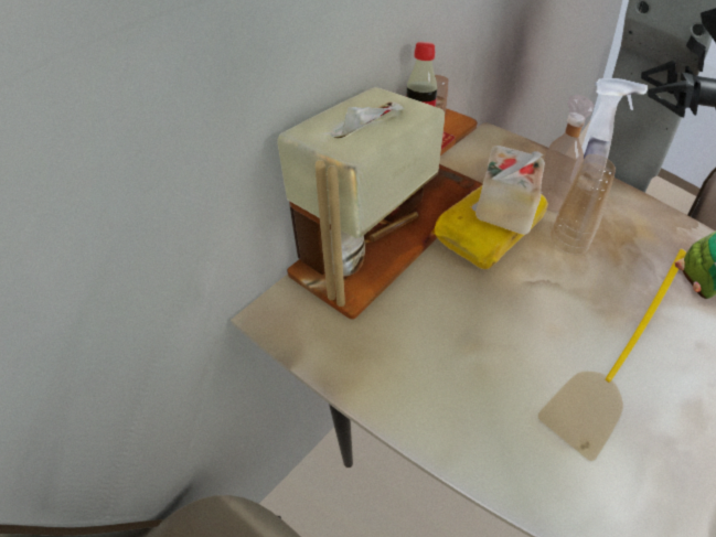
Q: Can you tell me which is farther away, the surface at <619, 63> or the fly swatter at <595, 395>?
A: The surface at <619, 63>.
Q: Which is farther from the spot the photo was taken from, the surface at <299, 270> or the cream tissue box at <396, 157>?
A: The surface at <299, 270>.
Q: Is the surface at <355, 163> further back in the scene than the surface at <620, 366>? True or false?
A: False.
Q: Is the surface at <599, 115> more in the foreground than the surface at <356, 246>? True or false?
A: False.
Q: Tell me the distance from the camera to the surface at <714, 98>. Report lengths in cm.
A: Approx. 54.0 cm.
